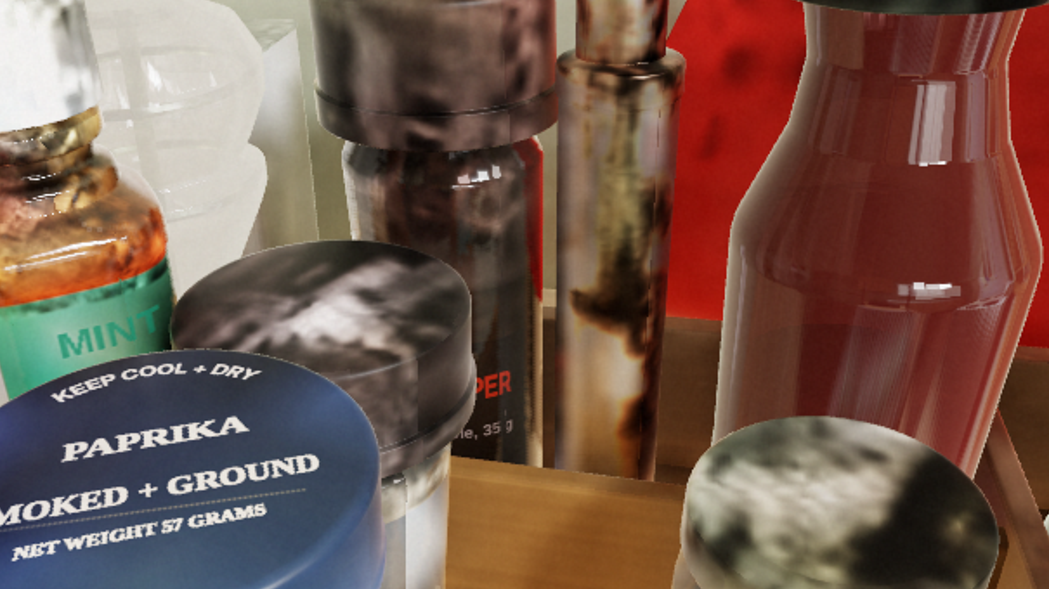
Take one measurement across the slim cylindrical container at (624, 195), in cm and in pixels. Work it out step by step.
Real span: about 2.3 cm
Endpoints: (556, 191), (674, 199)
Span in the image = sqrt((674 - 556)^2 + (199 - 191)^2) = 118 px
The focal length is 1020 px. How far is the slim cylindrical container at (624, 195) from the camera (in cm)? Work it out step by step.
Distance from the camera = focal length * real span / span in the image = 1020 * 2.3 / 118 = 19.9 cm
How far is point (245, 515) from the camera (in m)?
0.104
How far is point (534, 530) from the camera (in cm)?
21.8
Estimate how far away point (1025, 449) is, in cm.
24.7
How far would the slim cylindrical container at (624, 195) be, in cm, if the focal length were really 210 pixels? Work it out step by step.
Distance from the camera = focal length * real span / span in the image = 210 * 2.3 / 118 = 4.1 cm
